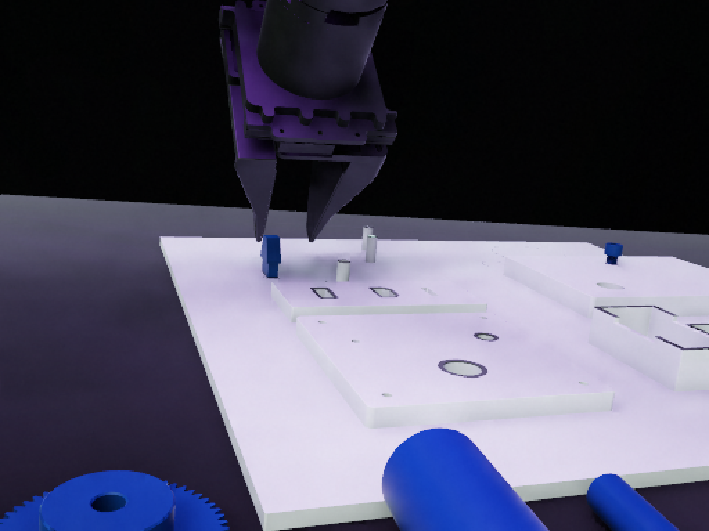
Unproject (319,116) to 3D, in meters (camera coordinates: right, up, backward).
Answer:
(-0.018, 0.077, -0.389)

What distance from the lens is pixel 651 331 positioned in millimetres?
410

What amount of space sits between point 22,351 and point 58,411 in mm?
69

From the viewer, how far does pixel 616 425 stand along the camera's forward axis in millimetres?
302

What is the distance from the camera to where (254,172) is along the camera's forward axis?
394mm

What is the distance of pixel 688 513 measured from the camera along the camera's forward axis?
0.825ft

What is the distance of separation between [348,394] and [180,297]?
6.70 inches

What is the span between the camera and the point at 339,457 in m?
0.26

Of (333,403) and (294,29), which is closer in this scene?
(333,403)

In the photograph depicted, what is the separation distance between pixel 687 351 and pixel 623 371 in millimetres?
34

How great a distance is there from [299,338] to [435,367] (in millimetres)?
78

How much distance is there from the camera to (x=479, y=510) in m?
0.18

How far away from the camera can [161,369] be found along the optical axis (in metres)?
0.34

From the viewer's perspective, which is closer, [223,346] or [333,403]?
[333,403]

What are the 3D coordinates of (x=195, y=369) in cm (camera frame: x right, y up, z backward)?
(-7.1, -4.7, -33.8)

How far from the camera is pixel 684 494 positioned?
0.867ft

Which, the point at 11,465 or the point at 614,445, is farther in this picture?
the point at 614,445
